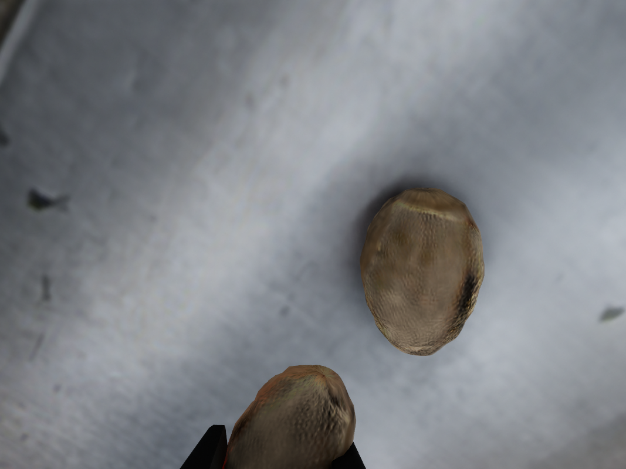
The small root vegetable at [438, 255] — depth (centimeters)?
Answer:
12.7 centimeters
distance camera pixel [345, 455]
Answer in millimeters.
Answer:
87 millimeters
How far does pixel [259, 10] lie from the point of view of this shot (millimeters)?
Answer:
140 millimeters
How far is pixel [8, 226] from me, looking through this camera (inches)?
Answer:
6.8 inches
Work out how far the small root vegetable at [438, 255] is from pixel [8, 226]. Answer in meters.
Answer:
0.158 meters
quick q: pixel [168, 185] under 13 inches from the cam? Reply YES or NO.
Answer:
YES
